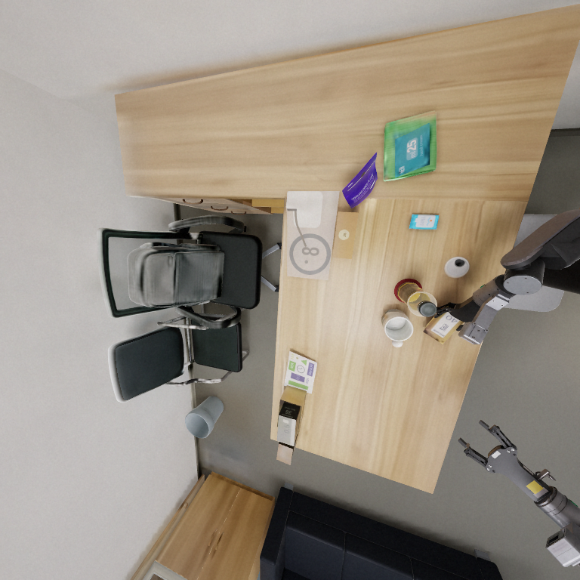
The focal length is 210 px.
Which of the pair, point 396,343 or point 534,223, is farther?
point 534,223

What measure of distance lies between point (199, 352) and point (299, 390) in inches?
40.38

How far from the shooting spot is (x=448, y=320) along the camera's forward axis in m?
0.70

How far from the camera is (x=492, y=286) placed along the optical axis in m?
0.53

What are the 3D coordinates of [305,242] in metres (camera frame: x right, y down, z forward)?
(0.061, -0.190, 0.840)

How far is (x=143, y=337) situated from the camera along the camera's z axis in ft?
4.30

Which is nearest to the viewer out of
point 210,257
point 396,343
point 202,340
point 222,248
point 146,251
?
point 396,343

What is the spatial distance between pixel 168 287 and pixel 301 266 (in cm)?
71.6

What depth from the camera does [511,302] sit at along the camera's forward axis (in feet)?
3.67

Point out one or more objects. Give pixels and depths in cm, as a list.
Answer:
- teal sachet [415,155]: 65.6 cm
- white round disc [458,263]: 71.3 cm
- green rectangular slab [409,124]: 64.8 cm
- visitor chair [142,373]: 134.9 cm
- office chair [109,248]: 99.3 cm
- backpack [172,279]: 109.7 cm

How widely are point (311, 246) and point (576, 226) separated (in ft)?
2.12

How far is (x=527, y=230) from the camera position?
3.410ft

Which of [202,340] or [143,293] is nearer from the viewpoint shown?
[143,293]

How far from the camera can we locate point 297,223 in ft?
2.73

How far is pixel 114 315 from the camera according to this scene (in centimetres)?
105.0

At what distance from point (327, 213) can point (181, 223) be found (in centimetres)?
81.4

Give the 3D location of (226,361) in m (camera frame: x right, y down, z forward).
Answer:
(-0.488, 0.546, 1.621)

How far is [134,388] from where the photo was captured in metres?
1.32
